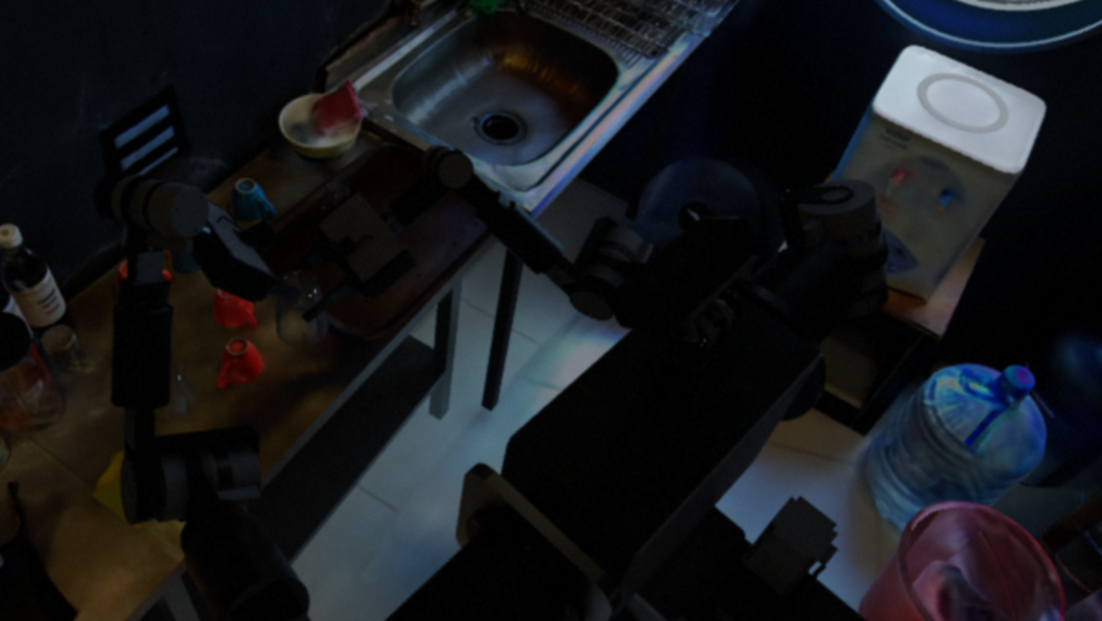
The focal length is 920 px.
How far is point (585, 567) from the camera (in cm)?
84.3
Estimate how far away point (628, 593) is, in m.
0.991
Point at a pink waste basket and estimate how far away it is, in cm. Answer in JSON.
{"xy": [990, 608], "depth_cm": 184.5}
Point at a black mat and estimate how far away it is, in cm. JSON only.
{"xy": [3, 593], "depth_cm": 119.4}
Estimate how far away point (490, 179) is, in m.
1.732
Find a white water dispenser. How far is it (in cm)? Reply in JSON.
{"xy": [917, 129], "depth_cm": 184.2}
